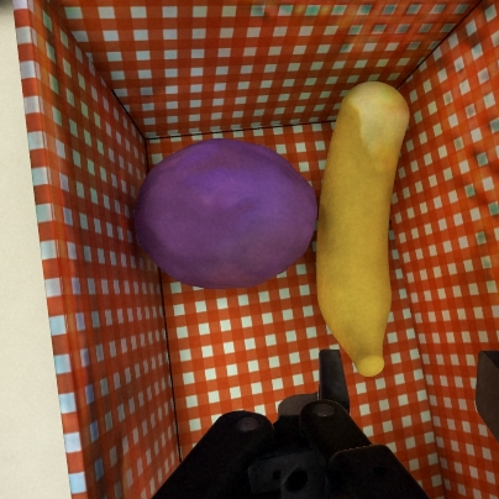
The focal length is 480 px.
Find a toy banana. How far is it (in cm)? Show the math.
Position in the image: (350, 315)
Edges: (345, 350), (372, 81)
Apparent span = sqrt((372 - 345)**2 + (350 - 81)**2) = 270 px
Actual span ~ 12.0 cm
Distance from the camera = focal length * actual span / apparent span = 480 * 12.0 / 270 = 21.3 cm
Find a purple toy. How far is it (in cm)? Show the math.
Position in the image: (242, 193)
Edges: (134, 213), (317, 213)
Apparent span = 317 - 134 = 183 px
Actual span ~ 7.5 cm
Distance from the camera = focal length * actual span / apparent span = 480 * 7.5 / 183 = 19.7 cm
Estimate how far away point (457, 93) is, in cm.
21.2
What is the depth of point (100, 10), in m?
0.165
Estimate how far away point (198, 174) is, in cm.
18.9
